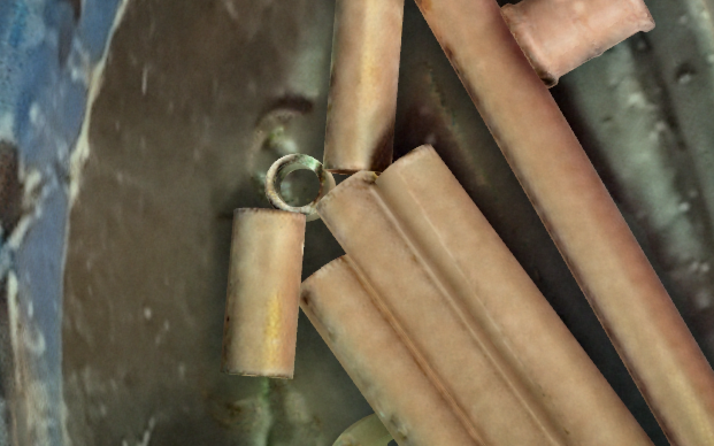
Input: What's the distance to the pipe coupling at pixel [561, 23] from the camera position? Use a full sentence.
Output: Seen from the camera, the pipe coupling at pixel [561, 23] lies at a depth of 40.6 cm.
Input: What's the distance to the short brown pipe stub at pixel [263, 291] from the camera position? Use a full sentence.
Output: Seen from the camera, the short brown pipe stub at pixel [263, 291] lies at a depth of 41.2 cm.
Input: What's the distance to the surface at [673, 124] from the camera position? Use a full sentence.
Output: Seen from the camera, the surface at [673, 124] lies at a depth of 42.2 cm.
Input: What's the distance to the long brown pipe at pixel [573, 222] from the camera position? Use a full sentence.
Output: Seen from the camera, the long brown pipe at pixel [573, 222] lies at a depth of 40.6 cm.
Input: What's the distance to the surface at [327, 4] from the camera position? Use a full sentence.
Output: Seen from the camera, the surface at [327, 4] lies at a depth of 43.7 cm.
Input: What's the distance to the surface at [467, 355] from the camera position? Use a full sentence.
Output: Seen from the camera, the surface at [467, 355] lies at a depth of 41.0 cm.
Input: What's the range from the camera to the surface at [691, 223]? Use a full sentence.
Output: Measured from the camera, the surface at [691, 223] is 41.8 cm away.
